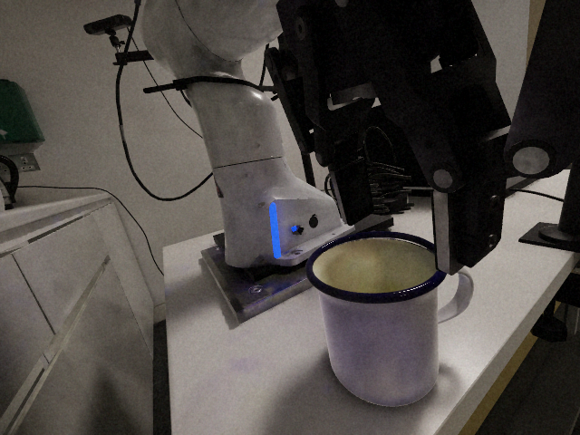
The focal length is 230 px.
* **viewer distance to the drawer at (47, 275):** 496 millimetres
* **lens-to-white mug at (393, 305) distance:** 116 millimetres
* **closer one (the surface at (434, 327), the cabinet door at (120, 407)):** The surface at (434, 327)
